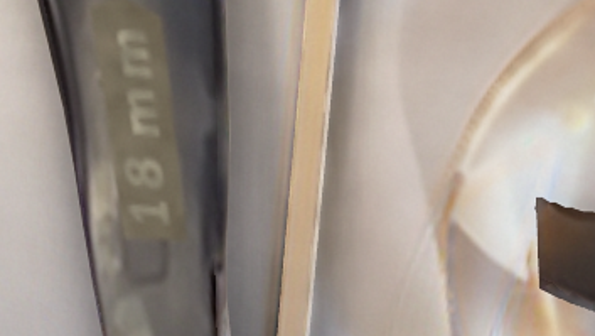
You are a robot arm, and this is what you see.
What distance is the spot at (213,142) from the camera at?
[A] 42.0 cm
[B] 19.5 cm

[B] 19.5 cm

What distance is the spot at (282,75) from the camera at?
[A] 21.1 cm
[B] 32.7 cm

[A] 21.1 cm

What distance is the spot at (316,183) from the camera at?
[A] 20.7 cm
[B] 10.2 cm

[A] 20.7 cm

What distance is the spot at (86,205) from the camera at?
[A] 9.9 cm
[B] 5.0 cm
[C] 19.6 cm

[C] 19.6 cm

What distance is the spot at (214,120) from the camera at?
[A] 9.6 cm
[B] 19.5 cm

[B] 19.5 cm

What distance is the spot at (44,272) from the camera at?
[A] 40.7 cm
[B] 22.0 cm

[B] 22.0 cm

